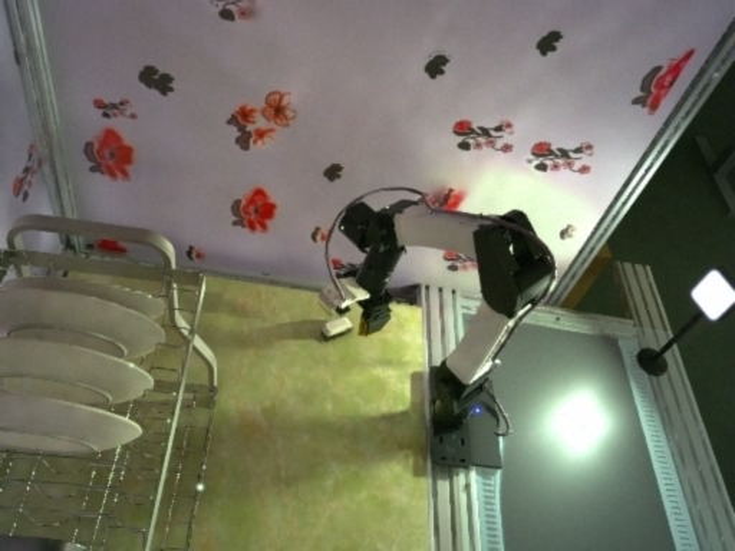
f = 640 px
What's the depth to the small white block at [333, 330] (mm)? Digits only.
1228

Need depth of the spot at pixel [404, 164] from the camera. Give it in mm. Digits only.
1164

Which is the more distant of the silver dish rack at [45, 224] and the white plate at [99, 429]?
silver dish rack

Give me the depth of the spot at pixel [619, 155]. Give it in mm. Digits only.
1132

